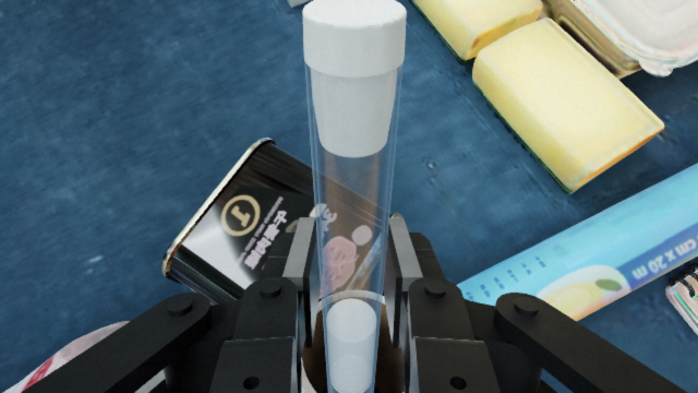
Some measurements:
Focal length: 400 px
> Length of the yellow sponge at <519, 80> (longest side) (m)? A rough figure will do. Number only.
0.11
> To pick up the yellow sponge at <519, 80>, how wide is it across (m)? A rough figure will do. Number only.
0.07
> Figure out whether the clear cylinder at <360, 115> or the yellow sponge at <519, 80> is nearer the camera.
clear cylinder
